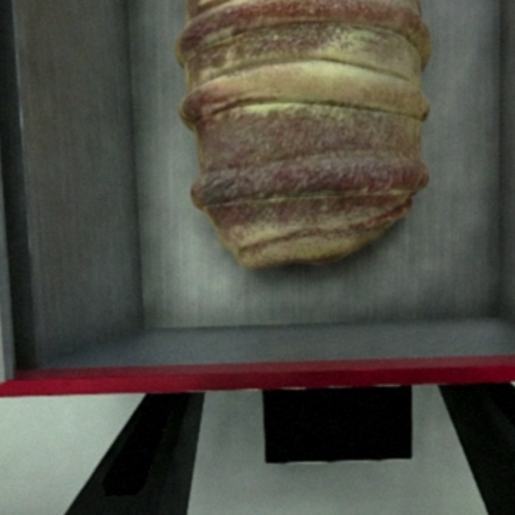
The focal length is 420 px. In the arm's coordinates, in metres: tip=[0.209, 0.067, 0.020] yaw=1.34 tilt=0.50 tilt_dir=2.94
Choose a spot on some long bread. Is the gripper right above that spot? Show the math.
Long bread: pixel (312, 145)
Where the gripper would land: (314, 339)
Error right in the image ≈ -0.001 m
Error up in the image ≈ 0.054 m
Image right, in the arm's axes = (cos(yaw), sin(yaw)) = (cos(1.34), sin(1.34)) = (0.229, 0.973)
Image up, in the arm's axes = (-sin(yaw), cos(yaw)) = (-0.973, 0.229)
Move = error right × image right + error up × image up = -0.001 × (0.229, 0.973) + 0.054 × (-0.973, 0.229) = (-0.053, 0.011) m
Goal = tip + move = (0.209, 0.067) + (-0.053, 0.011) = (0.156, 0.078) m
Length of the move = √((-0.053)² + 0.011²) = 0.054 m
Lined up (within 0.02 m)? 0.054 ≥ 0.02, so no
